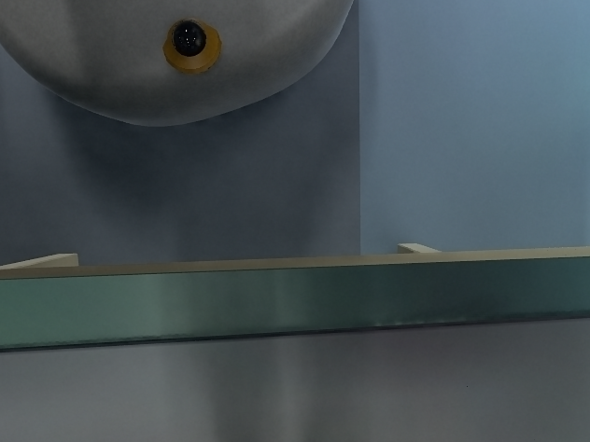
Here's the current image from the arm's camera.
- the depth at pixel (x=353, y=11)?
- 79 cm
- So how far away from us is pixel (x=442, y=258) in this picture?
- 12 cm
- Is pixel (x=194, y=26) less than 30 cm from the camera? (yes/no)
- no
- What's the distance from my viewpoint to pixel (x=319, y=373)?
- 10 cm
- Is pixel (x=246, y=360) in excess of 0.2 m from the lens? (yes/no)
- no
